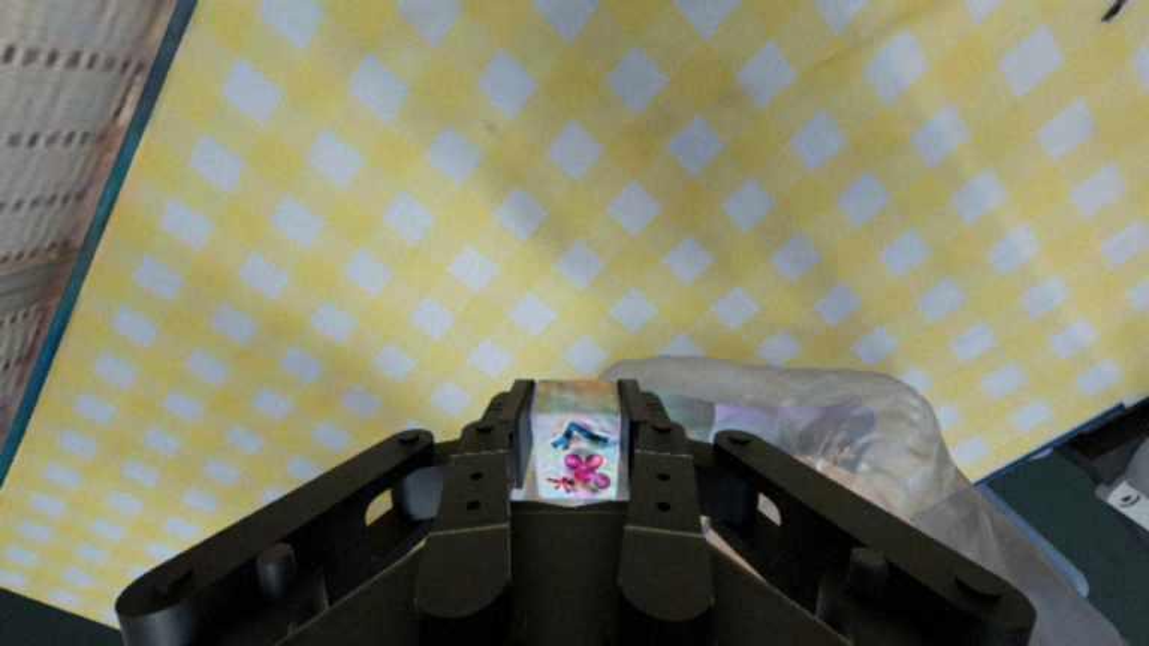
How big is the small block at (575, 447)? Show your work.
Actual size ≈ 4.5 cm
Endpoints: (575, 379), (575, 497)
Apparent size = 497 - 379 = 118 px
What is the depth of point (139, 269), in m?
0.304
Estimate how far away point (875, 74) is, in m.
0.248
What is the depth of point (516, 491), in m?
0.407
